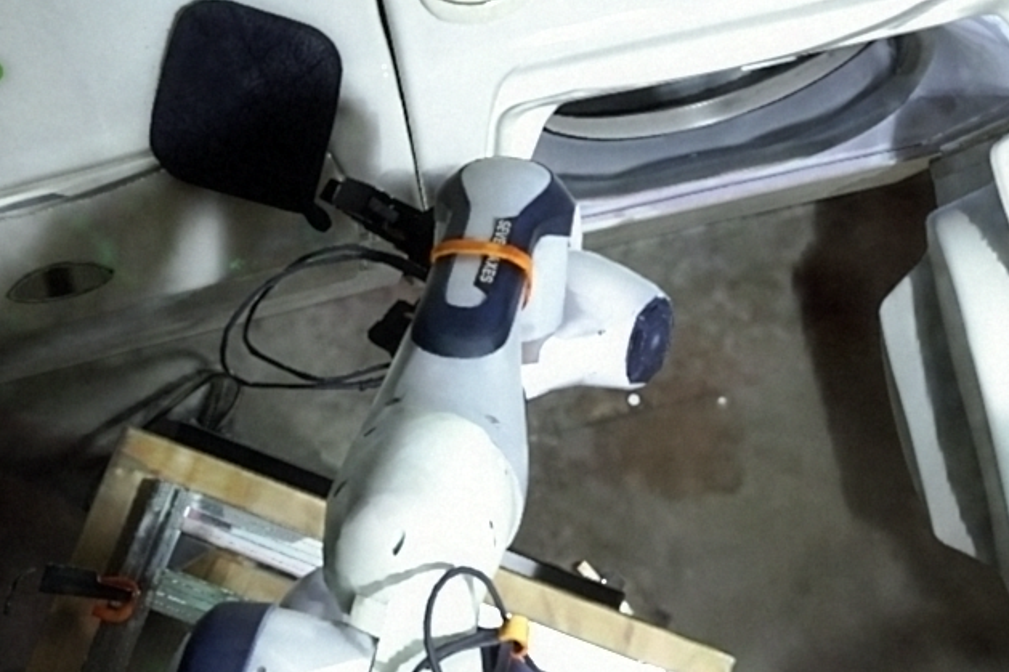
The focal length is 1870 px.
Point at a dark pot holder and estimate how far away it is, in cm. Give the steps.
Position in the image: (235, 72)
Edge pixels: (232, 195), (285, 16)
Apparent span = √((285 − 232)² + (195 − 16)²) = 187 px
Actual span ≈ 16.7 cm
Depth = focal length × actual span ÷ apparent span = 1870 × 16.7 ÷ 187 = 167.0 cm
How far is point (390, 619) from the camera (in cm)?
101.4
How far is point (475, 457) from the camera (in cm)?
106.6
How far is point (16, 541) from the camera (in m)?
2.532
